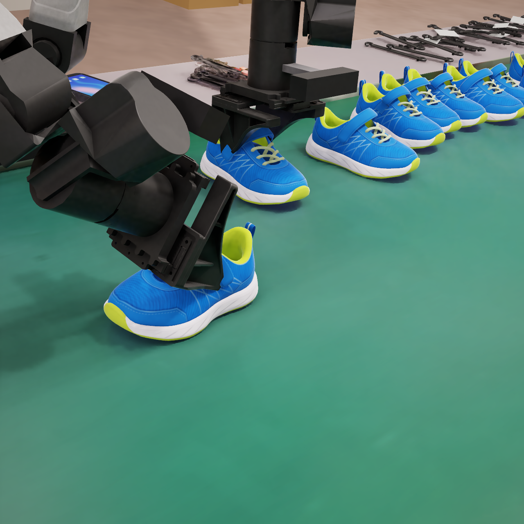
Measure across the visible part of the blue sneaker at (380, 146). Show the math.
Real size ≈ 16.0 cm
Opposite edges: (315, 122), (420, 162)
Size in pixels = √((420 − 315)² + (162 − 122)²) = 112 px
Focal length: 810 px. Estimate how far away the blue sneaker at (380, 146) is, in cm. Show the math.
Depth = focal length × real size ÷ size in pixels = 810 × 16.0 ÷ 112 = 115.7 cm
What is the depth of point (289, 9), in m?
0.93
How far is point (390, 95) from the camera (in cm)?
125.8
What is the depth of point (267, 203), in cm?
100.1
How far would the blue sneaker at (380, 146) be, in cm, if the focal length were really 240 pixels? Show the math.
Depth = focal length × real size ÷ size in pixels = 240 × 16.0 ÷ 112 = 34.3 cm
